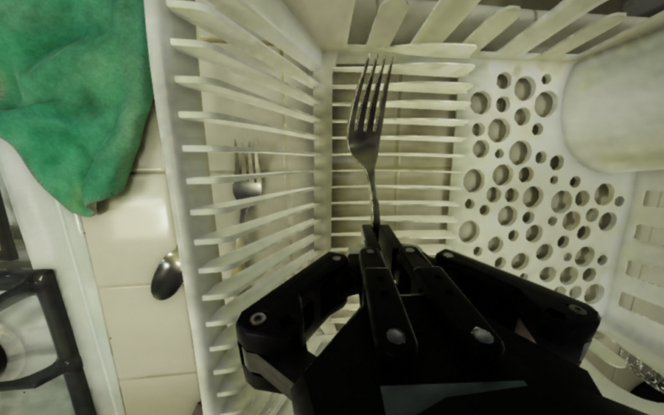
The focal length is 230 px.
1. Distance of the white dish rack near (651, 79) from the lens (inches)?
6.2
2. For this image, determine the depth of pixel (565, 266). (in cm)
24.8
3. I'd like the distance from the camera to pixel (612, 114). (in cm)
18.0
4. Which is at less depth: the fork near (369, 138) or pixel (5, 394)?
fork near (369, 138)
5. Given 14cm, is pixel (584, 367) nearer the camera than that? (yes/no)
No
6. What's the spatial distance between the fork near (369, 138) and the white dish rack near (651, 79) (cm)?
21.5
